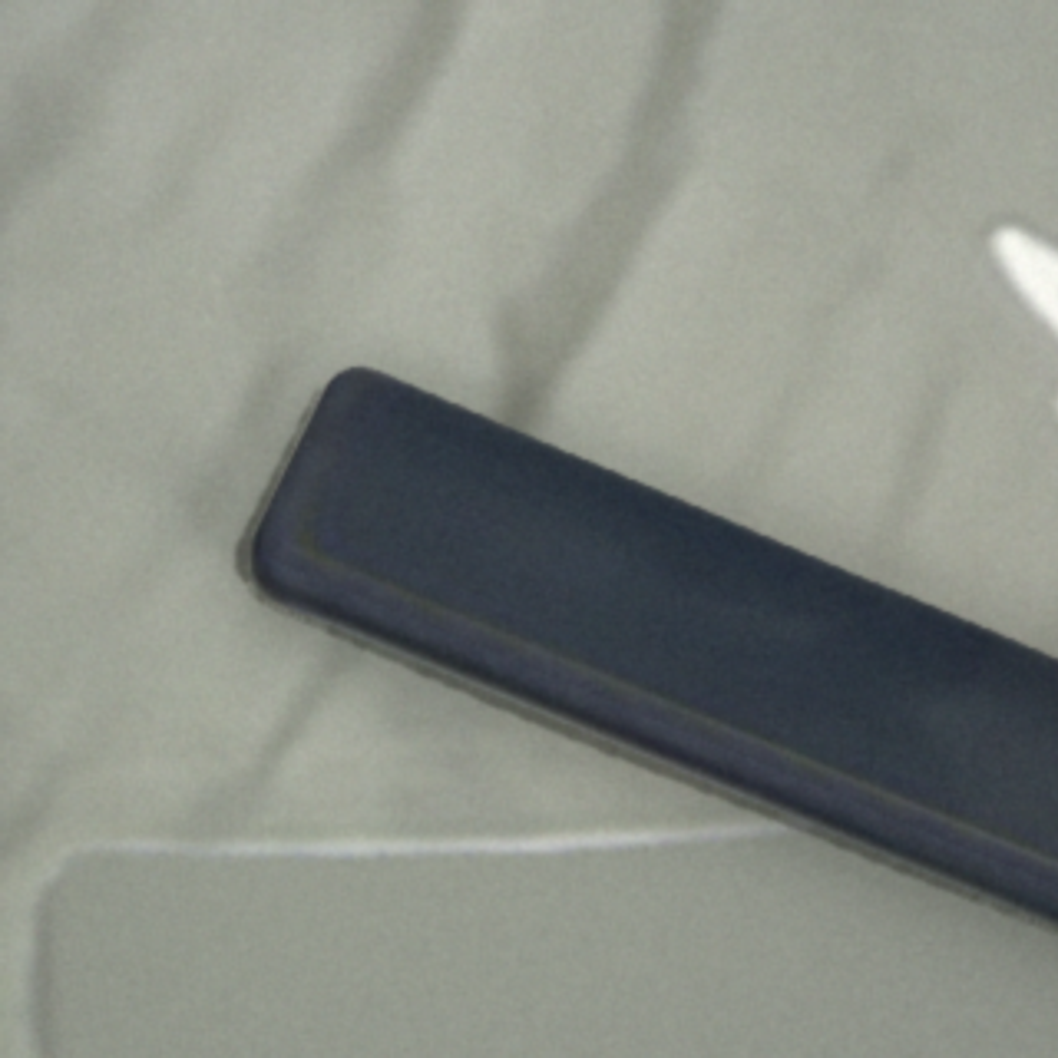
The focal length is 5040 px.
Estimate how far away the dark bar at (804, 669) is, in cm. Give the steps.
Actual span ≈ 3.7 cm
Edge pixels: (749, 800), (846, 570)
Span in the image = √((846 − 749)² + (800 − 570)²) = 250 px
Depth = focal length × actual span ÷ span in the image = 5040 × 3.7 ÷ 250 = 74.6 cm
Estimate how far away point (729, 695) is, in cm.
74.0
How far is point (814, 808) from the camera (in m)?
0.74
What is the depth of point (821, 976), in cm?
74.6
